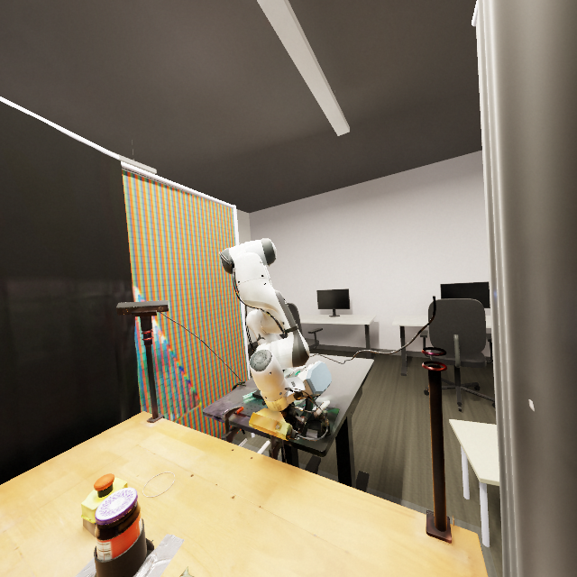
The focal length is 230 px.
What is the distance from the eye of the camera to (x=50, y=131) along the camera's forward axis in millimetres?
903

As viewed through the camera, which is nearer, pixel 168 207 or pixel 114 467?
pixel 114 467

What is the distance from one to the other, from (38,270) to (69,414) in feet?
1.874

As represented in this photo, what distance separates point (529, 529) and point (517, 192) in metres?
0.508

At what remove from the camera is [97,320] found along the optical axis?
40.41 inches

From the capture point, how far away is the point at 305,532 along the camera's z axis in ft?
1.614

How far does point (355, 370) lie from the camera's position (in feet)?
4.442

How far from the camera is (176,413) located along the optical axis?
4.751ft

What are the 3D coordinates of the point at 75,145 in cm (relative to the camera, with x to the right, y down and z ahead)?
(-92.5, -62.0, 99.0)

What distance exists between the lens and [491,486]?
1460 millimetres

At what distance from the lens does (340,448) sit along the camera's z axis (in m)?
1.160

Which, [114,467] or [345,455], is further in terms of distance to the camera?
[345,455]

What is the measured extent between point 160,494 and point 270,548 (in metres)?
0.335

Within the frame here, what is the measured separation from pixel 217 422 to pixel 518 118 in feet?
6.766

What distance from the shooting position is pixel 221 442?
798 mm

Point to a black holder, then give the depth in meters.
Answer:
(111,569), 0.411 meters

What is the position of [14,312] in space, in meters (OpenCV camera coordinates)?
(-0.934, 0.082, 0.779)
